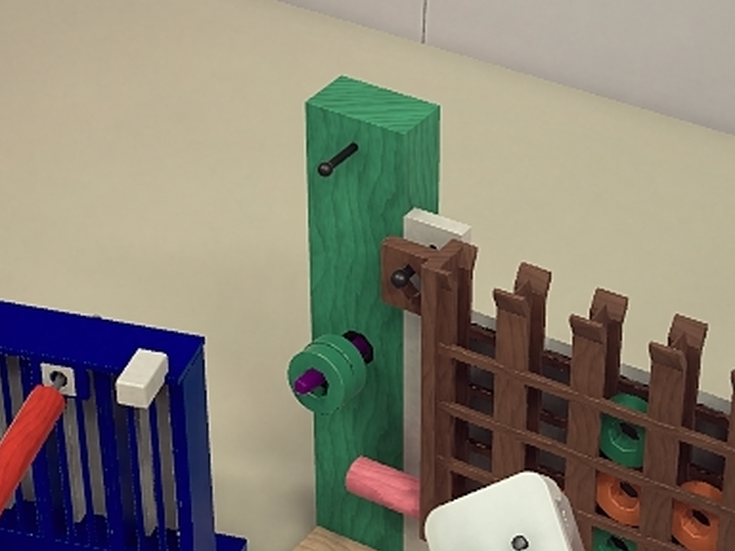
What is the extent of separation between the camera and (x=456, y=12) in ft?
4.911

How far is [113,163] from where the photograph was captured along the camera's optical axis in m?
1.386

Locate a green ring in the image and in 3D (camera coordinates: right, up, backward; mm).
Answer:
(341, 368), at (-11, -40, -970)

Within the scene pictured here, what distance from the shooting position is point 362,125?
3.066ft

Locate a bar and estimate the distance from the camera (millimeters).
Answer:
[397,494], 999 millimeters

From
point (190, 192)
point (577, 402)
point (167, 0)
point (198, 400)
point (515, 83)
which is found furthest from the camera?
point (167, 0)

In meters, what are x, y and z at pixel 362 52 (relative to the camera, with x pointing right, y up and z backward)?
(-0.003, 0.149, -1.504)

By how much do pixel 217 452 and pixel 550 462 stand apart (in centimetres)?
23.7

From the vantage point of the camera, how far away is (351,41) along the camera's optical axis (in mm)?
1518

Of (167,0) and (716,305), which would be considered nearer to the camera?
(716,305)

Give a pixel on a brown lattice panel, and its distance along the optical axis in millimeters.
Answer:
(590,370), 897 millimeters

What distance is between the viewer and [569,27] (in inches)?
57.13

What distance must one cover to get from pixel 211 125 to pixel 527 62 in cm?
21.8

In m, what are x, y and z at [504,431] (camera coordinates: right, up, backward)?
(0.057, -0.065, -0.939)

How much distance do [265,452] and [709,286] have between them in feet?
0.944

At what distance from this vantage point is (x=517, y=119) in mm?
1428

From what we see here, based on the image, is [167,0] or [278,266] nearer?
[278,266]

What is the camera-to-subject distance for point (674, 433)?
34.92 inches

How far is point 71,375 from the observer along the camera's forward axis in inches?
38.21

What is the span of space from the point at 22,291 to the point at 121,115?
203 millimetres
